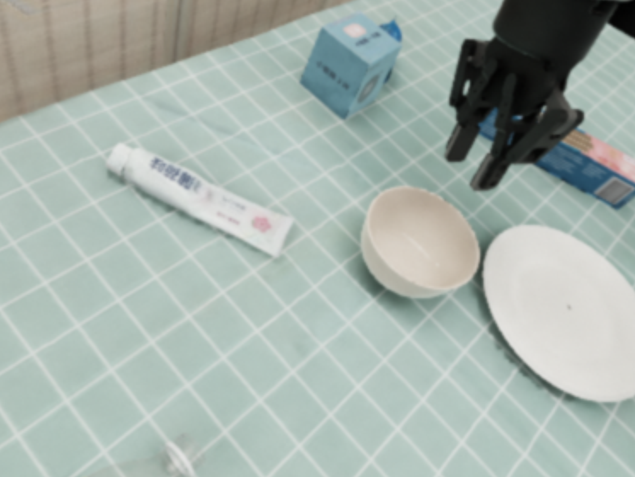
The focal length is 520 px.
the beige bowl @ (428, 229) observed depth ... 565 mm
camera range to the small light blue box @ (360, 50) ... 596 mm
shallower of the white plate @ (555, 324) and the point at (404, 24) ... the white plate @ (555, 324)
